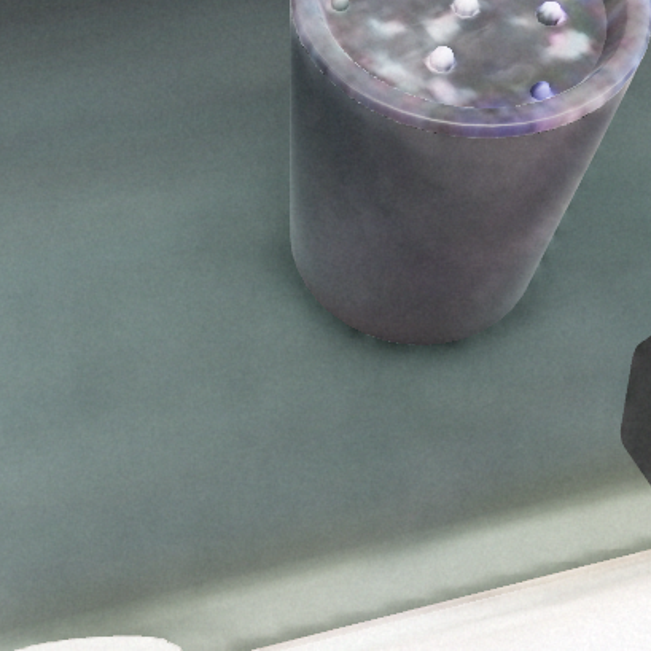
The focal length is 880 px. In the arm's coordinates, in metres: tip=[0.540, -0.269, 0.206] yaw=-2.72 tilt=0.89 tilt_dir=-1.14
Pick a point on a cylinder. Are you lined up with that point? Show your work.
Cylinder: pixel (492, 74)
Going straight down, the gripper lands at: (287, 596)
Gap right in the picture ≈ 0.040 m
Gap up in the picture ≈ 0.083 m
Picture right, in the arm's axes = (cos(yaw), sin(yaw)) = (cos(-2.72), sin(-2.72)) = (-0.912, -0.409)
Picture up, in the arm's axes = (-sin(yaw), cos(yaw)) = (0.409, -0.912)
Move = gap right * picture right + gap up * picture up = 0.040 * (-0.912, -0.409) + 0.083 * (0.409, -0.912) = (-0.003, -0.092) m
Target = tip + move = (0.540, -0.269) + (-0.003, -0.092) = (0.537, -0.361) m
Length of the move = sqrt((-0.003)^2 + (-0.092)^2) = 0.092 m
Lined up (within 0.02 m)? 0.092 >= 0.02, so no
